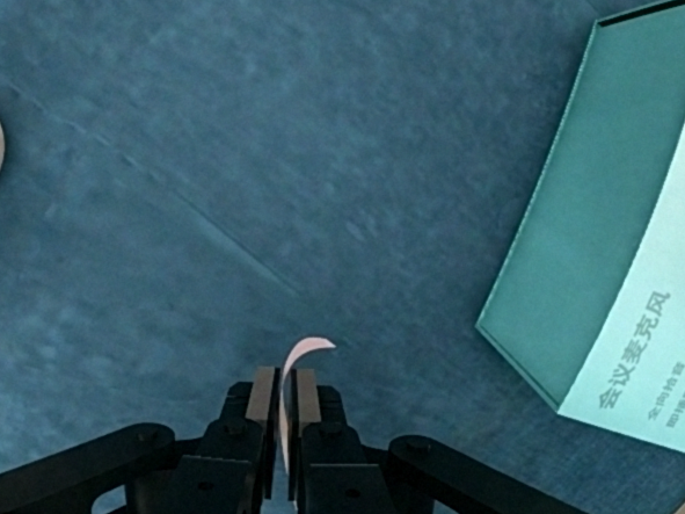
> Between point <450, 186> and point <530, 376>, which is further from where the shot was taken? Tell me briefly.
Point <450, 186> lies farther out.
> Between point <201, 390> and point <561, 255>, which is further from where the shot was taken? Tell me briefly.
Point <201, 390> lies farther out.
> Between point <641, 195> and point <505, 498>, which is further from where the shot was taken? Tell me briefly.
Point <641, 195> lies farther out.
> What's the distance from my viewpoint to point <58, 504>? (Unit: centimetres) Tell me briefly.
Close to 7.7 cm.
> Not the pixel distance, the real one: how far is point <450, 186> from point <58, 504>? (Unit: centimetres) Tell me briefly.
Around 20.9 cm, point to point.
